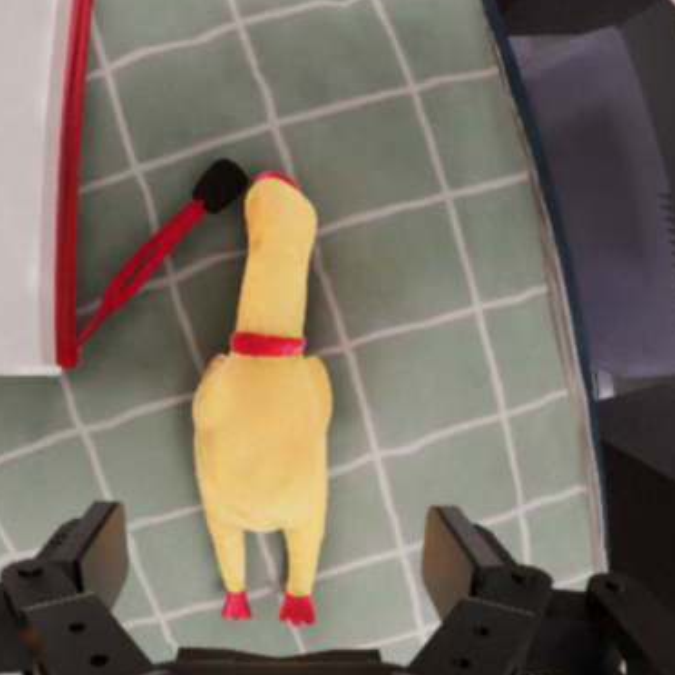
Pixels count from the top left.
Depth comparison of the point at (483, 666) and the point at (311, 487): the farther is the point at (311, 487).
From where the picture was taken, the yellow rubber chicken located at (274, 465) is about 0.170 m away.
From where the picture was taken, the point at (652, 623) is about 0.085 m away.
The estimated depth of the point at (581, 452) from the camera is 0.210 m.
distance from the yellow rubber chicken located at (274, 465) to the point at (17, 596) is roughly 0.093 m
The distance from the point at (483, 666) to the point at (581, 452) is 0.159 m.
The actual distance between the point at (318, 543) and the point at (652, 623) is close to 0.127 m.
The distance between the camera and the point at (238, 554) comes out to 0.192 m.
